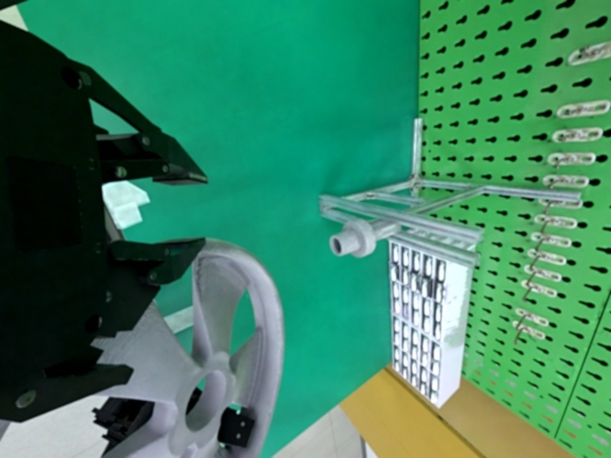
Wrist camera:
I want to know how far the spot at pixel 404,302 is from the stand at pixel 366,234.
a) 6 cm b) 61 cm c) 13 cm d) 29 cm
b)
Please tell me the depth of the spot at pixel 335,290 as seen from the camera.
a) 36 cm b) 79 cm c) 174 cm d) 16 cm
b)
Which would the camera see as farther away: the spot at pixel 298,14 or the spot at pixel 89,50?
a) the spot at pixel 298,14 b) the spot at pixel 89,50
a)
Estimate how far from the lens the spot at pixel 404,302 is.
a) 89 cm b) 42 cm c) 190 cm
a)
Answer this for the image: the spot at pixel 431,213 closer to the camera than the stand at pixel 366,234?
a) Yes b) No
b)
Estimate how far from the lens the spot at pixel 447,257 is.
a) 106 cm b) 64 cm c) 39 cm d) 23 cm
c)
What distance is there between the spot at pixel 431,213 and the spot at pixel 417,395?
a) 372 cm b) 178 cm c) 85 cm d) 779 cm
c)
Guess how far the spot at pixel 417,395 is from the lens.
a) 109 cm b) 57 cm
a)
